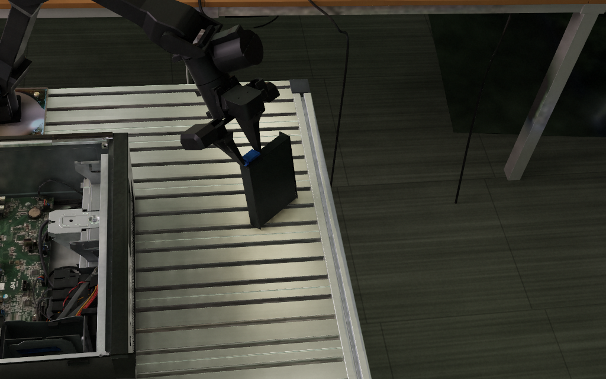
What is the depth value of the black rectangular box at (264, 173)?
1.41 m
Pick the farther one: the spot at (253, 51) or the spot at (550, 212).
the spot at (550, 212)
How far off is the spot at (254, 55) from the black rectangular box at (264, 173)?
0.24 m
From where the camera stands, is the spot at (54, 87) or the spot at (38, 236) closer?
the spot at (38, 236)
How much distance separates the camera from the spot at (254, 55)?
1.26 m
